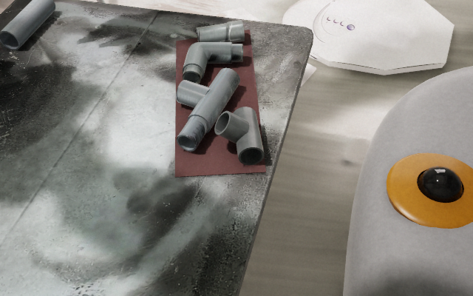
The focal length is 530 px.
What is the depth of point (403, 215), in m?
0.504
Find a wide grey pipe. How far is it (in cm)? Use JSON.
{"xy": [16, 29], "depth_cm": 70.9}
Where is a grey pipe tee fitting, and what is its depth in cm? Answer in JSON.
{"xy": [240, 120], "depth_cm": 55.1}
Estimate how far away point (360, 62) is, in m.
1.064
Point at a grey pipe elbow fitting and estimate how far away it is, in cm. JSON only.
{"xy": [196, 61], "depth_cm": 64.3}
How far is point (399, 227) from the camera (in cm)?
49.9
